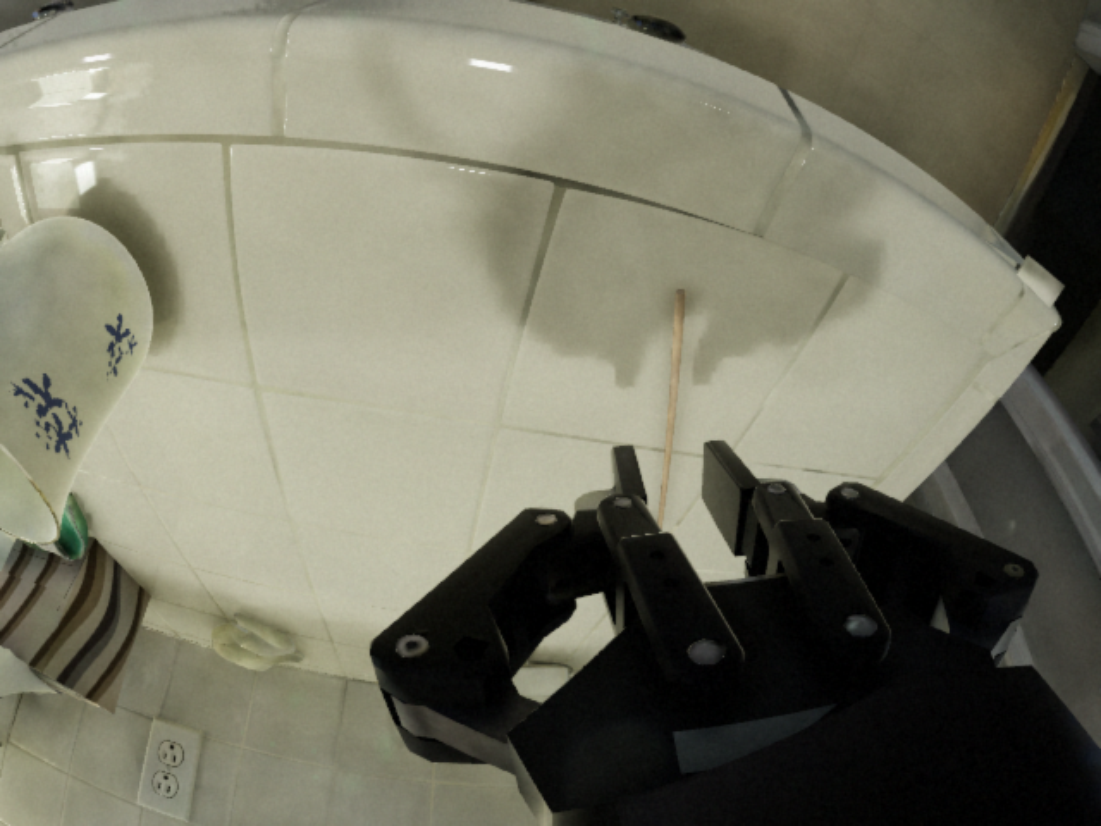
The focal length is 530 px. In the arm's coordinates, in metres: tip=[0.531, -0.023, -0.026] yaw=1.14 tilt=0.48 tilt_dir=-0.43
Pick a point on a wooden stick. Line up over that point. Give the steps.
Wooden stick: pixel (676, 332)
Going straight down, the gripper lands at: (646, 368)
Offset right in the image ≈ 0.010 m
Offset up in the image ≈ 0.020 m
Image right, in the arm's axes = (cos(yaw), sin(yaw)) = (cos(1.14), sin(1.14)) = (0.418, 0.909)
Image up, in the arm's axes = (-sin(yaw), cos(yaw)) = (-0.909, 0.418)
Move = offset right × image right + offset up × image up = 0.010 × (0.418, 0.909) + 0.020 × (-0.909, 0.418) = (-0.014, 0.017) m
Goal = tip + move = (0.531, -0.023) + (-0.014, 0.017) = (0.517, -0.006) m
Length of the move = √((-0.014)² + 0.017²) = 0.022 m
Lined up already (within 0.02 m)? 0.022 ≥ 0.02, so no
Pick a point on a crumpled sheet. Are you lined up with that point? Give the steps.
Crumpled sheet: pixel (241, 642)
Going straight down, the gripper lands at: (646, 368)
Offset right in the image ≈ -0.349 m
Offset up in the image ≈ -0.282 m
Image right, in the arm's axes = (cos(yaw), sin(yaw)) = (cos(1.14), sin(1.14)) = (0.418, 0.909)
Image up, in the arm's axes = (-sin(yaw), cos(yaw)) = (-0.909, 0.418)
Move = offset right × image right + offset up × image up = -0.349 × (0.418, 0.909) + (-0.282) × (-0.909, 0.418) = (0.110, -0.435) m
Goal = tip + move = (0.531, -0.023) + (0.110, -0.435) = (0.641, -0.458) m
Length of the move = √(0.110² + (-0.435)²) = 0.449 m
Lined up (within 0.02 m)? 0.449 ≥ 0.02, so no
